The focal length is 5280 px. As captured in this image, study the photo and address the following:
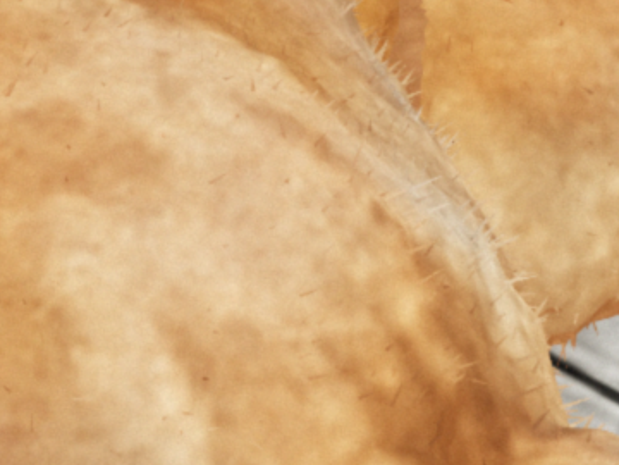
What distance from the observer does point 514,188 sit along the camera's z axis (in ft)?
2.401

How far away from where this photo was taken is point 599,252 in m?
0.738

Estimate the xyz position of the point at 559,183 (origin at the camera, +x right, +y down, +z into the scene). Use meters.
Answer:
(0.035, -0.007, 0.734)

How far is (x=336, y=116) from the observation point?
0.665 m

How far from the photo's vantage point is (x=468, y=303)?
656 millimetres

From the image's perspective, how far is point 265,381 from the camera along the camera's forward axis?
0.634m

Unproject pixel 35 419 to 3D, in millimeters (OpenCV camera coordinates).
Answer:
(-33, 22, 626)

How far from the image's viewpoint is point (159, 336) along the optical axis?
630 mm

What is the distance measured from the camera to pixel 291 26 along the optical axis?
0.682 meters

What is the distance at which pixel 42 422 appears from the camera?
0.626m

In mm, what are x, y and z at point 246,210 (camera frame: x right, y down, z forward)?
(-8, -3, 641)

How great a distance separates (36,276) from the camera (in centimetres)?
63.2

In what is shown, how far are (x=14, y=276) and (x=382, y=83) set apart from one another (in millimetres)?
80
